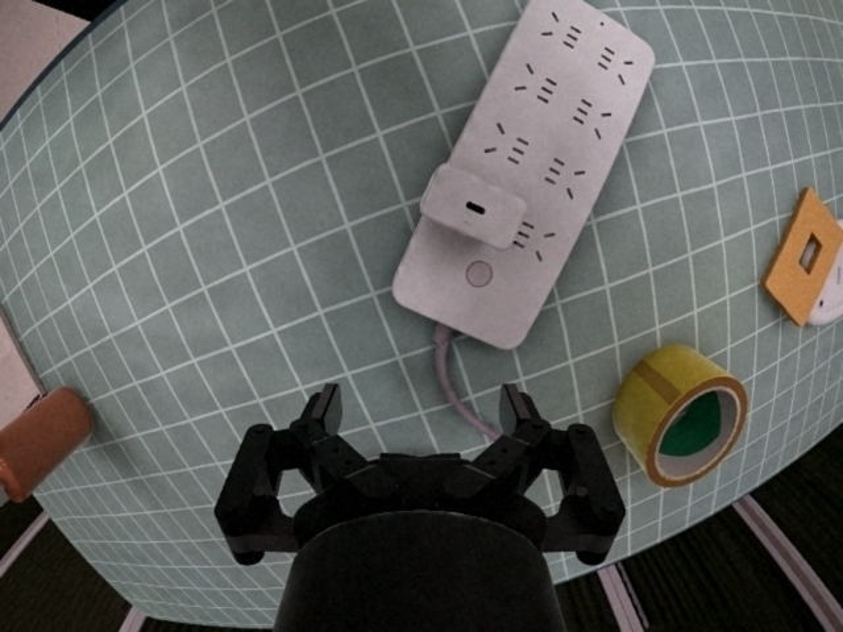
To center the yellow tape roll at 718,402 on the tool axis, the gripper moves 242 mm right and 39 mm down.
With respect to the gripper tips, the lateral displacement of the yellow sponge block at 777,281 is 311 mm right.
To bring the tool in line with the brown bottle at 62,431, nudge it left.
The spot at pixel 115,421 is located 318 mm from the end effector's fingertips.
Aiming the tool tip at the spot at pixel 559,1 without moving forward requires 83 mm right and 232 mm up.
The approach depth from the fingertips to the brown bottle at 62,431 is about 12 mm.
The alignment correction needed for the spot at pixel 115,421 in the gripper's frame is 301 mm left and 84 mm down.
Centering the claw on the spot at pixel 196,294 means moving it 165 mm left and 42 mm up.
